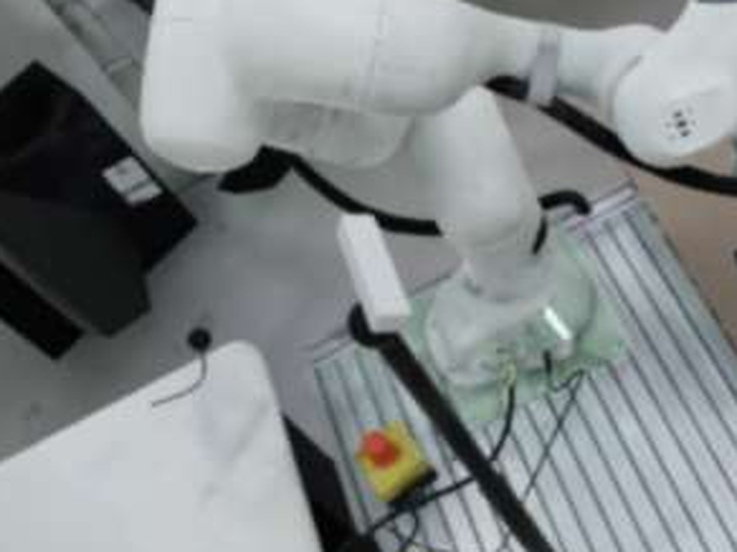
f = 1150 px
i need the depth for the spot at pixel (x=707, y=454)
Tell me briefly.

Approximately 1.32m.

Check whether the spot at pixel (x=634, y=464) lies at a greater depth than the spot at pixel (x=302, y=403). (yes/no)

No.

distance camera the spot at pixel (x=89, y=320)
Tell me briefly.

That's 2.32m.

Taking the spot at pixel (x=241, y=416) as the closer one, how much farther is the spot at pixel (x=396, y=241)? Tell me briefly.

1.13m more distance.

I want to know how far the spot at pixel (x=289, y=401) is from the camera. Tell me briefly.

It's about 2.53m away.

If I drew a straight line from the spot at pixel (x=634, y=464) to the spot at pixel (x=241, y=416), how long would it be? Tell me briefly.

The distance is about 0.51m.

